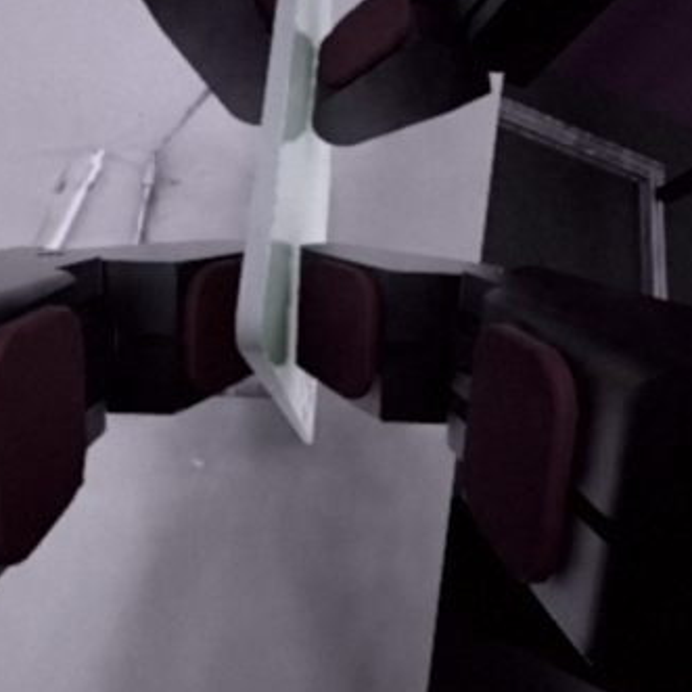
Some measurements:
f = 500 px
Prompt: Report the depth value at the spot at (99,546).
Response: 31.3 cm

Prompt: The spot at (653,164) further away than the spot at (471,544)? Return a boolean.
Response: true

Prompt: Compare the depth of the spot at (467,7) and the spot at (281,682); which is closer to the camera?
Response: the spot at (467,7)

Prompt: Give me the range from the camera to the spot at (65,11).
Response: 36.5 cm

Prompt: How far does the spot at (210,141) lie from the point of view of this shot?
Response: 38.9 cm

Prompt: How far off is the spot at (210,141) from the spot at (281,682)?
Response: 38.3 cm

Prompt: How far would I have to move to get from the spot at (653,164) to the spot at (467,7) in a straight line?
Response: 171.4 cm

